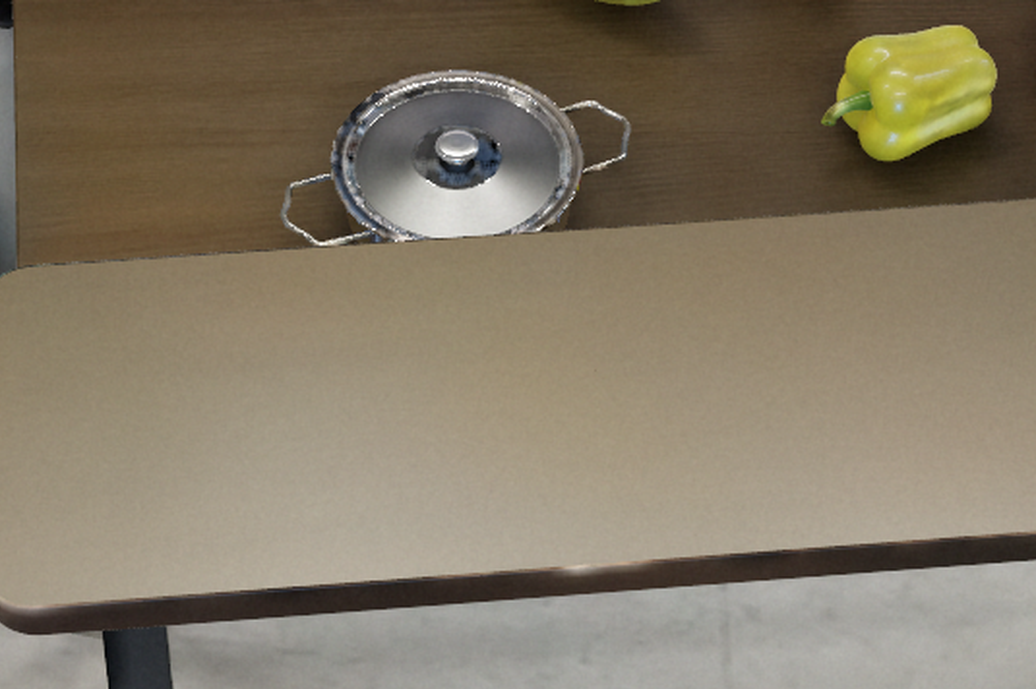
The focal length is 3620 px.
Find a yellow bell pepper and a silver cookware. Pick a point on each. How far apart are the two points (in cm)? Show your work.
Yellow bell pepper: pixel (897, 113), depth: about 144.7 cm
Silver cookware: pixel (463, 128), depth: about 143.9 cm
Gap in the image plane: about 17.3 cm
Depth gap = 144.7 - 143.9 = 0.8 cm
Straight-line distance = sqrt(gap in the image plane^2 + depth gap^2) = sqrt(17.3^2 + 0.8^2) = 17.3 cm
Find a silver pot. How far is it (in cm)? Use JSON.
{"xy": [363, 235], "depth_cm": 141.6}
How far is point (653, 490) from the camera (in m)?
1.210
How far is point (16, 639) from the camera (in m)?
2.191
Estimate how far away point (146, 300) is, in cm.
125.3
